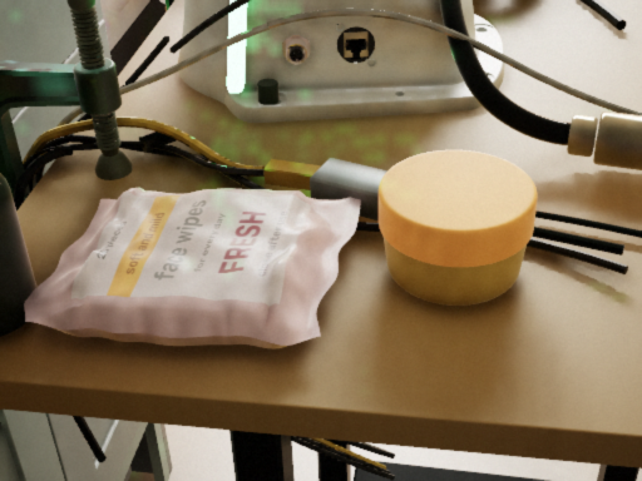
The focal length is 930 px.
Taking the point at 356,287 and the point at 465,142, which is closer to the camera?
the point at 356,287

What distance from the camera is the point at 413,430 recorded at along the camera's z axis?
0.371m

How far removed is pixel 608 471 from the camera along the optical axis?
1066mm

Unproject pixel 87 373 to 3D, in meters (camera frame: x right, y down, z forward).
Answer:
(-0.099, 0.057, 0.394)

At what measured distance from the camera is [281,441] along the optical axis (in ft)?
2.096

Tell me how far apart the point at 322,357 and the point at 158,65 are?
0.324 metres

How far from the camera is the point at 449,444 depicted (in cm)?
37.3

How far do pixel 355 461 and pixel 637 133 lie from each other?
0.340 meters

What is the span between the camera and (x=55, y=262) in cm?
46.1

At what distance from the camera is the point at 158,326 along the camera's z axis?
0.393 metres

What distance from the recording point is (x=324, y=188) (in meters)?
0.482

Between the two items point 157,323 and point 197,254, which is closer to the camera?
point 157,323

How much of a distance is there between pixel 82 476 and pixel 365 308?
27.54 inches

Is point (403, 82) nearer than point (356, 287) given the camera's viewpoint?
No

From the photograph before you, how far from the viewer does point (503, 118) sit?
20.15 inches

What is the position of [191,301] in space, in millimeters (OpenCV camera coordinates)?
(-55, 26, 395)

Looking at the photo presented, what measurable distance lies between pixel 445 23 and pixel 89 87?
207mm

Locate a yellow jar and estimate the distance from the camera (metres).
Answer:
(439, 291), 0.414 metres
